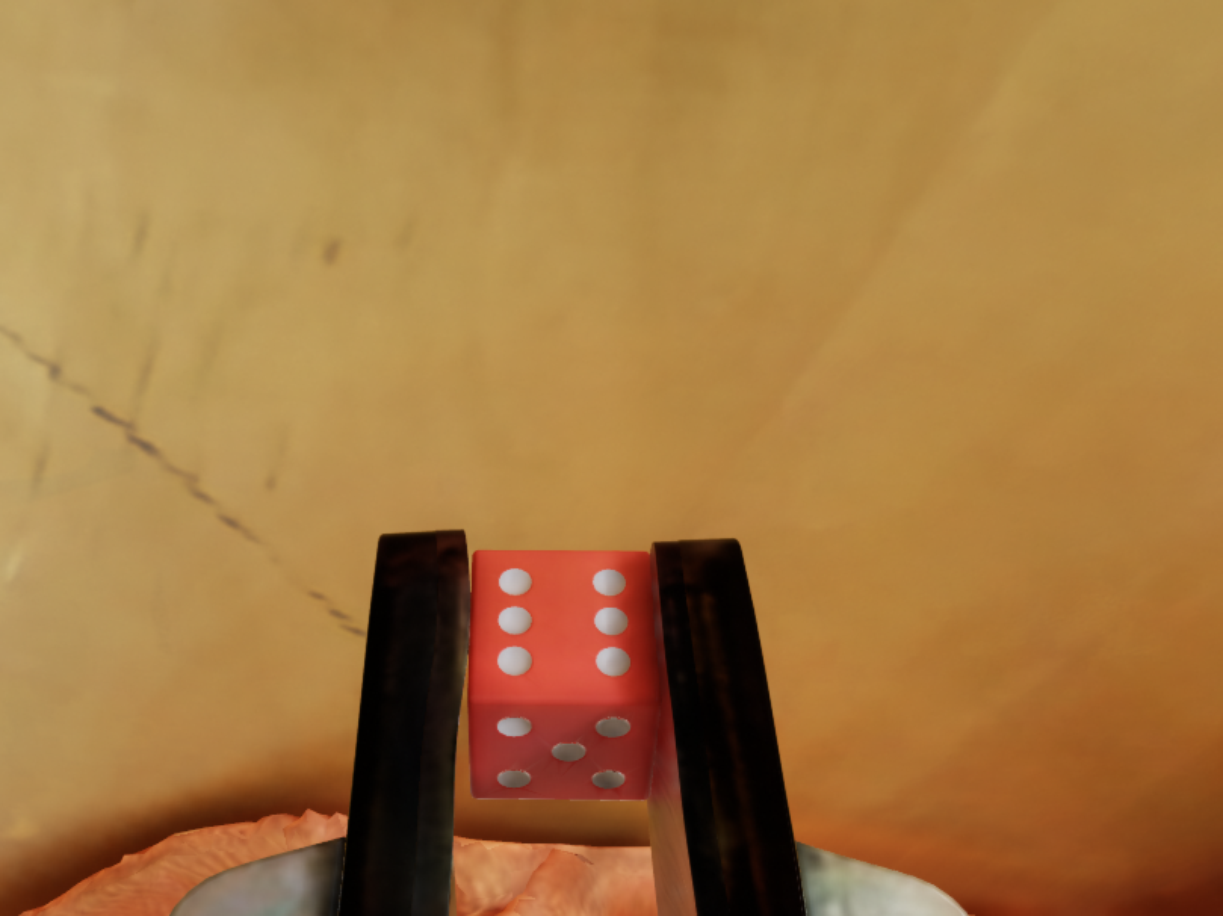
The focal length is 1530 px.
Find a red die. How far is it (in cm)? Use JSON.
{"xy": [578, 671], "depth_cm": 11.2}
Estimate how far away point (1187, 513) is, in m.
0.187
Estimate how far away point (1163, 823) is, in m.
0.240
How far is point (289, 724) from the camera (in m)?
0.214
